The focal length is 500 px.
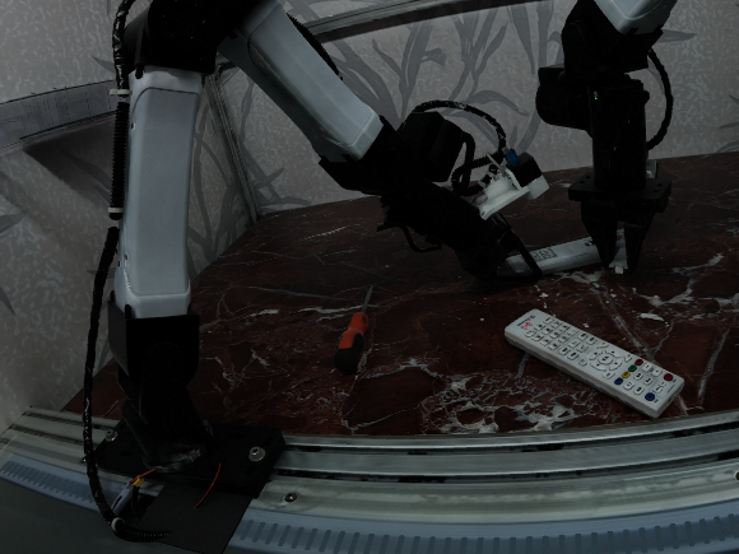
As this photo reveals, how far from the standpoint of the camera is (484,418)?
41.2cm

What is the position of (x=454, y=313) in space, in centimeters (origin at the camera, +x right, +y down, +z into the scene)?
(9.8, 4.3, 57.6)

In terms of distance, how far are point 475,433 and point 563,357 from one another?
108mm

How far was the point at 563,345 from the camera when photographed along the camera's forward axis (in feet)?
1.449

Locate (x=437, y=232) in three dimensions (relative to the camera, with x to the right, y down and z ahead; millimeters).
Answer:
(78, -50, 566)

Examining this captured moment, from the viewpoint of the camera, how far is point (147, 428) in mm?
379

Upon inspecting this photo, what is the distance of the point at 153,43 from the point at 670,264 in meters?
0.599

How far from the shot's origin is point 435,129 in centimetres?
55.3

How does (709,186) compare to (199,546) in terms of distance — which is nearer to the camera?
(199,546)

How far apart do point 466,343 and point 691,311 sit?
0.816 ft

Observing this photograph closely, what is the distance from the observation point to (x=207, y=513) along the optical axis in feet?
1.197

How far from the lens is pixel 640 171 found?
0.443m

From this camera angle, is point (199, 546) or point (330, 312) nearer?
point (199, 546)

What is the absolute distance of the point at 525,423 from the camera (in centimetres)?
39.4

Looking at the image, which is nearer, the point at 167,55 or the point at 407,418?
the point at 167,55

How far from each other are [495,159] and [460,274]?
169mm

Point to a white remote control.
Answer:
(547, 345)

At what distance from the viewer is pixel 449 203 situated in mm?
554
